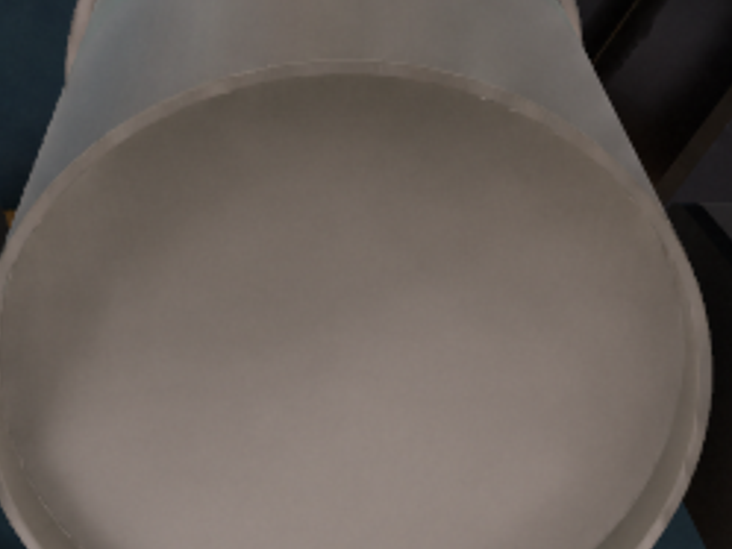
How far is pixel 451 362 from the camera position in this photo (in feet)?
0.265

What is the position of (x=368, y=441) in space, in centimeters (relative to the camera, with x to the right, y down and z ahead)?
(0.0, 1.3, 8.3)

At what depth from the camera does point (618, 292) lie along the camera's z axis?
0.259ft

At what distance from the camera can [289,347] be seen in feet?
0.261

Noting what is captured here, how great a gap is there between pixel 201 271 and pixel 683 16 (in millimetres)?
179

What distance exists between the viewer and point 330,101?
72mm

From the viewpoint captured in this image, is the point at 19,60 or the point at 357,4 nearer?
the point at 357,4

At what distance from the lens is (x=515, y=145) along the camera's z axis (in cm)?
7.4

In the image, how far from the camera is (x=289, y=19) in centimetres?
7.4

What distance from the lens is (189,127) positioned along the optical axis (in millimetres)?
72

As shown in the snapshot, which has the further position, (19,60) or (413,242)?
(19,60)

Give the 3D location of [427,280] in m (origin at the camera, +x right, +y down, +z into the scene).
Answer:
(0.004, 0.000, 0.078)

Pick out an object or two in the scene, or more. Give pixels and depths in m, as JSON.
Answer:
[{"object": "paper cup", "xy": [342, 312], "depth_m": 0.079}]

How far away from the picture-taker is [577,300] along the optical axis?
79 mm

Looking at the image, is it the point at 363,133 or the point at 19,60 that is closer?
the point at 363,133

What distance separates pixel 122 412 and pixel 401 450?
0.070 feet

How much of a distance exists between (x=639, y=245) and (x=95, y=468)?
1.73 inches
